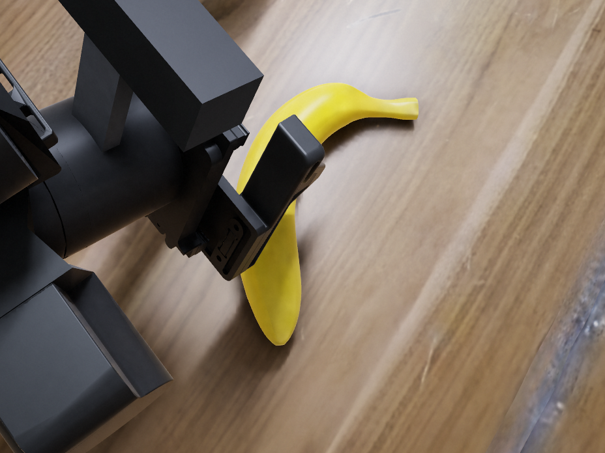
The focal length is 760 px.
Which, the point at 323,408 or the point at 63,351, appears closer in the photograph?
the point at 63,351

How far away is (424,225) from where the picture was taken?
0.449 meters

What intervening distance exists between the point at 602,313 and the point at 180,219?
25.5cm

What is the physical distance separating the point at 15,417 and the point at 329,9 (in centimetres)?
34.8

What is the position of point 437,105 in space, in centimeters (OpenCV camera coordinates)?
(8.5, -7.6, 47.4)

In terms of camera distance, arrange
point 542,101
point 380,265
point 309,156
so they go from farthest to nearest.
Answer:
point 542,101 > point 380,265 > point 309,156

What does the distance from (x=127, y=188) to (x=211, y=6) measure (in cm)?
23.5

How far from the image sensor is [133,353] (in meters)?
0.259

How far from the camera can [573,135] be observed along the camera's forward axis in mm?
471

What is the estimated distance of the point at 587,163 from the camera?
0.466 m

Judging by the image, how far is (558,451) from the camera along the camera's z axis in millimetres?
413

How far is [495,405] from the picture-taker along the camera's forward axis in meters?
0.419

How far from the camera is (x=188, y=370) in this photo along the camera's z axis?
41.8 centimetres

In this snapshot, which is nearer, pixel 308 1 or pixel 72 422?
pixel 72 422

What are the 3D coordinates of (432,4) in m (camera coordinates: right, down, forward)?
(0.085, -0.145, 0.496)

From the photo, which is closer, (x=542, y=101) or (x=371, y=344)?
(x=371, y=344)

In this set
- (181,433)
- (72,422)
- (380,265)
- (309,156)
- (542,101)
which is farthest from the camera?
(542,101)

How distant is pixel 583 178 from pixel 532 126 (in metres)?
0.044

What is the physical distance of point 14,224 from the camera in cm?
23.7

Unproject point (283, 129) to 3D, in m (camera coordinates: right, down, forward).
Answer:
(-0.007, -0.037, 0.290)

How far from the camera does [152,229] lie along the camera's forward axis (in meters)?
0.442

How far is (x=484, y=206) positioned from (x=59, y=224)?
0.875ft

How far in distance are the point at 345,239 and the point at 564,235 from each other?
131 mm
